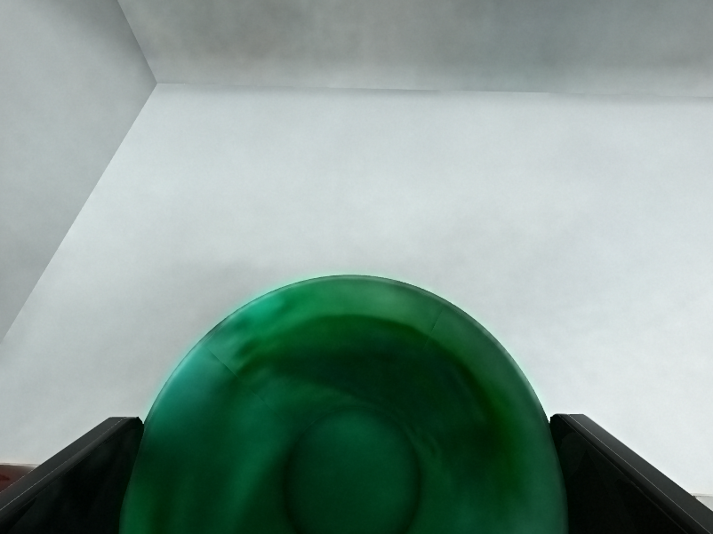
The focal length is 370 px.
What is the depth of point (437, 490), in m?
0.117
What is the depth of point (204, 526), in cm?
8.3
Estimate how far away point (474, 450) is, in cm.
9.8
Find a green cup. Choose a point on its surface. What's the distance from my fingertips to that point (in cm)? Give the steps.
Where the fingertips would meet: at (347, 437), depth ≈ 8.2 cm
Green cup: at (398, 455), depth ≈ 13.7 cm
Ahead = object depth - fingertip depth = 13.7 - 8.2 = 5.5 cm
Right of the fingertips ≈ 1.7 cm
Down from the fingertips ≈ 3.2 cm
Distance = √(ahead² + right² + down²) = √(5.5² + 1.7² + 3.2²) = 6.6 cm
